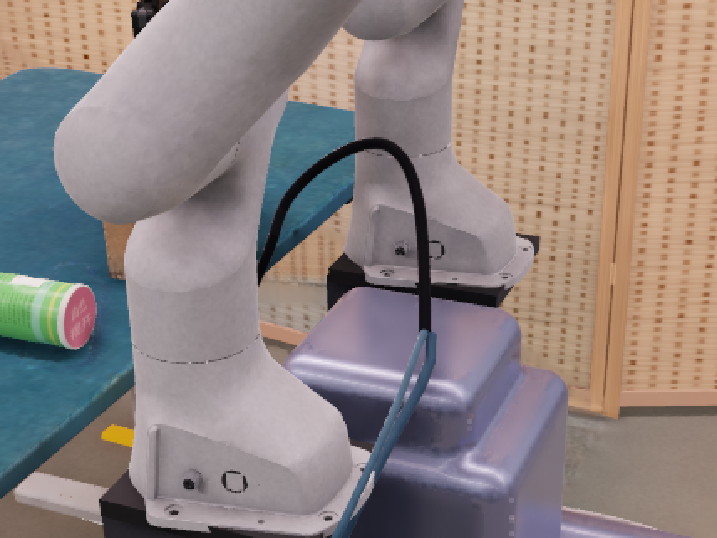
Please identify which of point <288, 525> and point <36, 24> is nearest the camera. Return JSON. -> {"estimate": "point <288, 525>"}
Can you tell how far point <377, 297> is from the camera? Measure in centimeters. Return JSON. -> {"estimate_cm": 156}
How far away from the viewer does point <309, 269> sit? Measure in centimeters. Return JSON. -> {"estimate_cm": 291}
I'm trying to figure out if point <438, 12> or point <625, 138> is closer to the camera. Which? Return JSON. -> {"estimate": "point <438, 12>"}
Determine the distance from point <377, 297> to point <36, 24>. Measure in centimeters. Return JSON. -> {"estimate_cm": 162}
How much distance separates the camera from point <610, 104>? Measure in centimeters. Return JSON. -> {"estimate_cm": 252}
